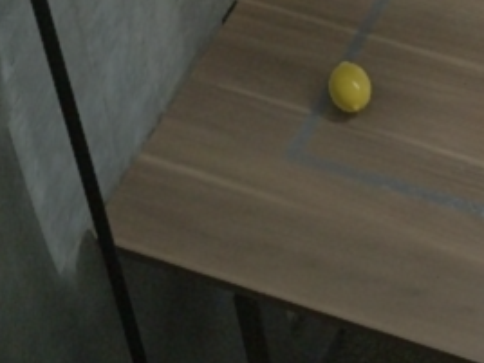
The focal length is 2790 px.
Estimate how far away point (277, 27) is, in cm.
436.5
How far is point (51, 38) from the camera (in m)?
3.613
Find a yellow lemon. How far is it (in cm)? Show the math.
Pixel: (347, 94)
Endpoints: (334, 71), (366, 103)
Size in the image = √((366 − 334)² + (103 − 71)²) = 45 px
Real size ≈ 6.9 cm
Depth = focal length × real size / size in the image = 2790 × 6.9 / 45 = 427.8 cm
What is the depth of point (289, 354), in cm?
480.2
